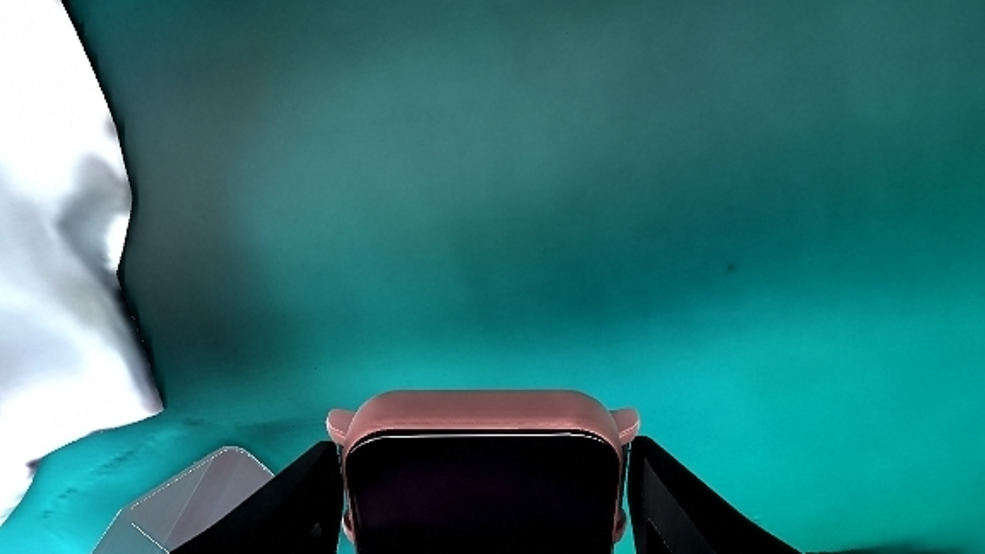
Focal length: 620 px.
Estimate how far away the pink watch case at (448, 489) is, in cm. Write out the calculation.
True size ~ 4.6 cm
Edge pixels: (344, 489), (624, 489)
Apparent size = 624 - 344 = 280 px
Depth = focal length * true size / apparent size = 620 * 4.6 / 280 = 10.2 cm
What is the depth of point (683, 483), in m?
0.09
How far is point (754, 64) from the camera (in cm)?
14.4
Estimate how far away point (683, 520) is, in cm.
8.3
